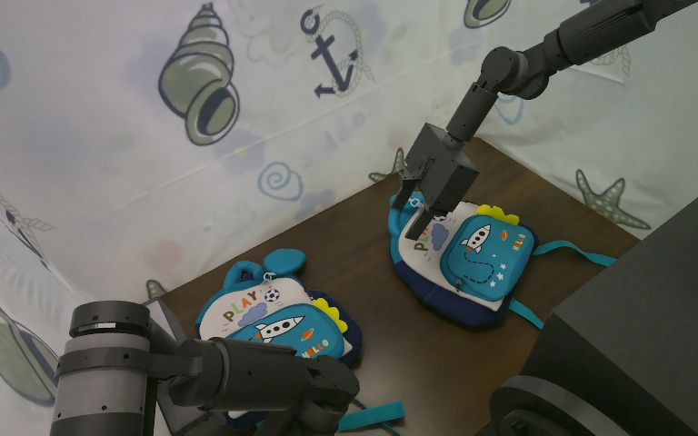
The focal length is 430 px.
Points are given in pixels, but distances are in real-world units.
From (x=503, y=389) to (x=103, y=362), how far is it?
0.297 meters

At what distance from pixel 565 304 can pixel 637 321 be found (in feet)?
0.147

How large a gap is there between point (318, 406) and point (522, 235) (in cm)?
59.5

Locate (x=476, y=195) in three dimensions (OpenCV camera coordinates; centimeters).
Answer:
(32.0, -5.6, 108.7)

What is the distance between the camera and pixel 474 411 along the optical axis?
73.9cm

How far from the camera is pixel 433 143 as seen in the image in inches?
29.40

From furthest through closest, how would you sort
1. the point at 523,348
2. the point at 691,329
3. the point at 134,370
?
the point at 523,348 > the point at 134,370 > the point at 691,329

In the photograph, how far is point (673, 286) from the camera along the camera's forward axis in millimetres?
308

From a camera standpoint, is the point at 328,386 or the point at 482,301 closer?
the point at 328,386

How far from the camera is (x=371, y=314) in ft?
2.892

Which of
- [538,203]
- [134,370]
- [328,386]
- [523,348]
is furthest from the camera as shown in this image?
[538,203]

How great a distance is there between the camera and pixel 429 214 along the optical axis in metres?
0.746

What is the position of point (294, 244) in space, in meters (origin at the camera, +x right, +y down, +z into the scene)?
(-0.130, 0.063, 1.026)

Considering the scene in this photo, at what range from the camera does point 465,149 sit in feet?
3.980

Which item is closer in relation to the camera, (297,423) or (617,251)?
(297,423)

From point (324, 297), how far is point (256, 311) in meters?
0.137

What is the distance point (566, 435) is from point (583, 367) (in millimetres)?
48

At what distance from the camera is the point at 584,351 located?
29.3 centimetres

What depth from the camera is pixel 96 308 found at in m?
0.335

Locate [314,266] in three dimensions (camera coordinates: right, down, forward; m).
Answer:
(-0.077, 0.110, 0.977)

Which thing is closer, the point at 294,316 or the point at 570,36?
the point at 570,36

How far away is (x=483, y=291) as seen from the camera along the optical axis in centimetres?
83.8

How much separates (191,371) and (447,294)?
1.917ft
